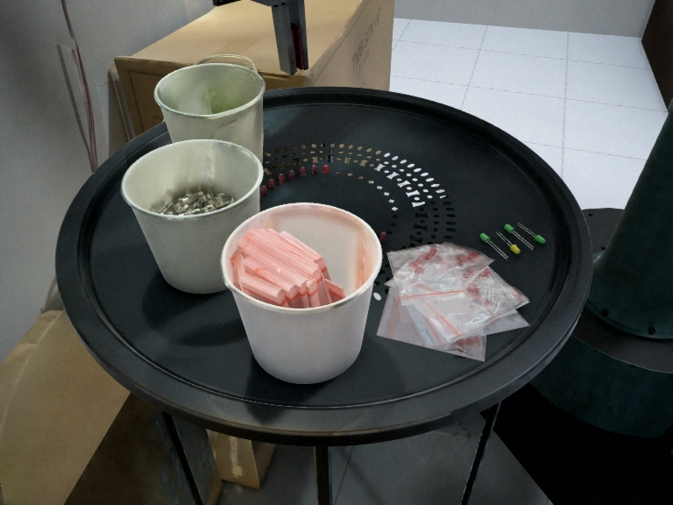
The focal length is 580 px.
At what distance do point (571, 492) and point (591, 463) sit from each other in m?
0.086

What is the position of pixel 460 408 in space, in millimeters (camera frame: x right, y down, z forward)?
(82, 103, 380)

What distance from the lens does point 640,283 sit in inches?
41.92

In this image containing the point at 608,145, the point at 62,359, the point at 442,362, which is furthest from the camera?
the point at 608,145

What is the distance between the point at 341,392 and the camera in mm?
402

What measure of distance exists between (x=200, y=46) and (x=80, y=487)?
74.2cm

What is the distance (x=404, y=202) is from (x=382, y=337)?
0.174 m

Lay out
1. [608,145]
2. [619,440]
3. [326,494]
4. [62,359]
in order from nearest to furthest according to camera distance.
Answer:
1. [326,494]
2. [62,359]
3. [619,440]
4. [608,145]

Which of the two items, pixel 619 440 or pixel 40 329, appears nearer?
pixel 40 329

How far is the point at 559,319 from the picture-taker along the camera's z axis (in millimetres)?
436

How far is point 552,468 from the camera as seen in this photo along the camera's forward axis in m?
1.187

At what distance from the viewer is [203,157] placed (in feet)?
1.616

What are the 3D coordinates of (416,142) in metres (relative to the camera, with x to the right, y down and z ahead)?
(0.090, -0.123, 0.648)

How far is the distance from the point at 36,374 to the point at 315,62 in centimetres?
63.6

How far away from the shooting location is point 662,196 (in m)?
0.965

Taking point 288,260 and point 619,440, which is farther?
point 619,440

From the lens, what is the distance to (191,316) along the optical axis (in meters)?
0.456

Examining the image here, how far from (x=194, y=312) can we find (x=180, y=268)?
0.037m

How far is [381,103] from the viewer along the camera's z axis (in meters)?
0.708

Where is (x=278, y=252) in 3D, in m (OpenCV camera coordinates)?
(-0.037, 0.000, 0.366)

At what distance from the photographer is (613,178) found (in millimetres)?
1968

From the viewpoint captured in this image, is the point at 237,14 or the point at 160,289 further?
the point at 237,14

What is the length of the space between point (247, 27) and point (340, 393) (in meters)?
0.943
